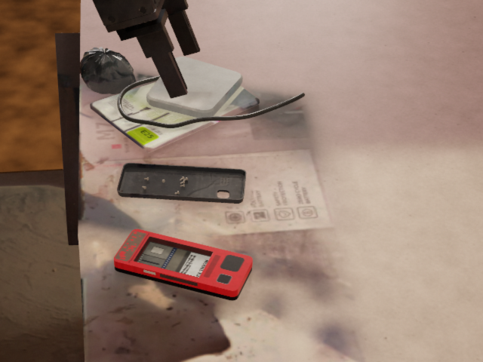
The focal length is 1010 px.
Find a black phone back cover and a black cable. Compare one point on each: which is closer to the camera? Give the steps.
Black phone back cover: at (199, 186), depth ≈ 96.7 cm
Black cable: at (143, 82), depth ≈ 109.8 cm
Compare the depths: 96.7 < 109.8
Closer: black phone back cover
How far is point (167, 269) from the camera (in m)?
0.855
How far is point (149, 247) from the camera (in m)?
0.885
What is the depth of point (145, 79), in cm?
110.1
